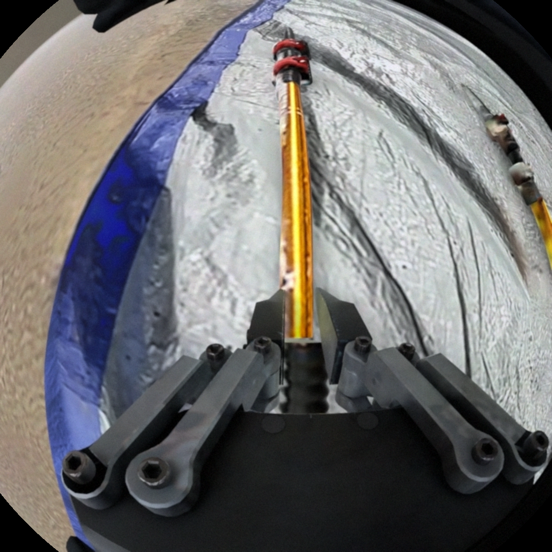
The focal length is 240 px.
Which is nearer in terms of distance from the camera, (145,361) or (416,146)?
(145,361)

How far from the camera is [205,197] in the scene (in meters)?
0.157

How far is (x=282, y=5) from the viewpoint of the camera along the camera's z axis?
9.54 inches

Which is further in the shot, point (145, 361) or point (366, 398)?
point (145, 361)

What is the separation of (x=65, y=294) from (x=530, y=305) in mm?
407

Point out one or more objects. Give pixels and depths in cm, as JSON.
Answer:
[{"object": "orange hiking pole", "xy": [295, 193], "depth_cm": 13.2}]

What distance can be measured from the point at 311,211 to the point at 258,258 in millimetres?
43

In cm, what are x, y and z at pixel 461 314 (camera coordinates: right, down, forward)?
(13.1, 2.7, 13.5)

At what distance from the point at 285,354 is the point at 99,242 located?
16.2 centimetres

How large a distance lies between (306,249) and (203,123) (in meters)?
0.148

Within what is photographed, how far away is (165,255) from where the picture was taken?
14.9cm

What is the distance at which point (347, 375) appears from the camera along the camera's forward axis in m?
0.065

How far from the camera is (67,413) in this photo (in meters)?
0.126

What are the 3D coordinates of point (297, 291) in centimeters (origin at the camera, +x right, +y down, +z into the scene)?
(1.1, 0.8, 11.9)

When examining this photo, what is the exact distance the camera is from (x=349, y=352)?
6.4 centimetres

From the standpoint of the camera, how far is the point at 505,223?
148 millimetres

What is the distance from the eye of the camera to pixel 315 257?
0.478ft

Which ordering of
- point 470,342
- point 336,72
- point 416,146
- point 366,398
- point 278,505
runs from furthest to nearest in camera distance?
point 336,72 > point 416,146 > point 470,342 > point 366,398 > point 278,505
